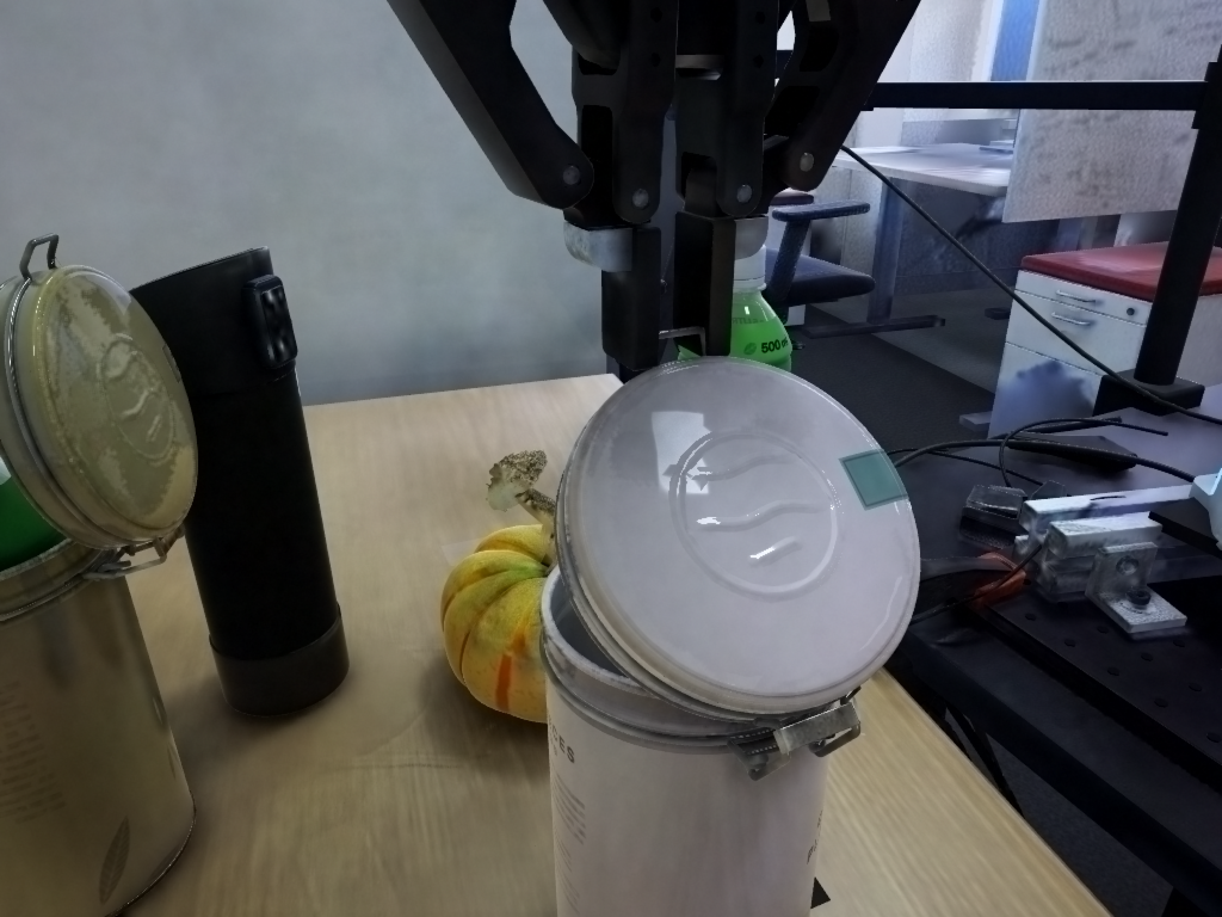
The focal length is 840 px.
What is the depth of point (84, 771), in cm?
30.5
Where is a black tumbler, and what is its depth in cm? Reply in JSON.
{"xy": [282, 625], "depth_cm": 41.2}
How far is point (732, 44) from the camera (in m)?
0.195
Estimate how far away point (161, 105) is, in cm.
73.6
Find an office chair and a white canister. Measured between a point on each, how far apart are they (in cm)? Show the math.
Office chair: pixel (784, 274), depth ≈ 201.6 cm
White canister: pixel (723, 531), depth ≈ 19.8 cm
Gap across the image ≈ 60.1 cm
Depth gap = 201.6 - 19.8 = 181.8 cm
Straight-line distance = √(gap across the image² + depth gap²) = √(60.1² + 181.8²) = 191.5 cm
